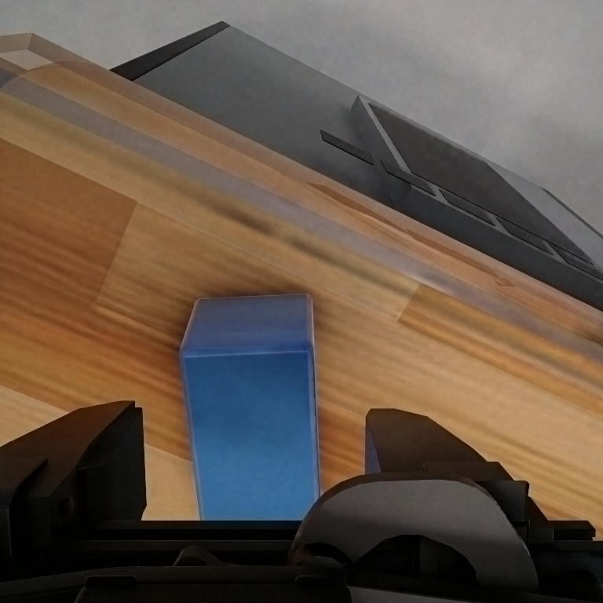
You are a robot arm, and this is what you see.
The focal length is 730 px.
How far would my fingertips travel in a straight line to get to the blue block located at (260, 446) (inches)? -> 0.7in
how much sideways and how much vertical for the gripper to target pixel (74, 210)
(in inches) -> Left: 1.7in / up: 1.8in
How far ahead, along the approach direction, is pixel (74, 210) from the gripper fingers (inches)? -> 1.3in
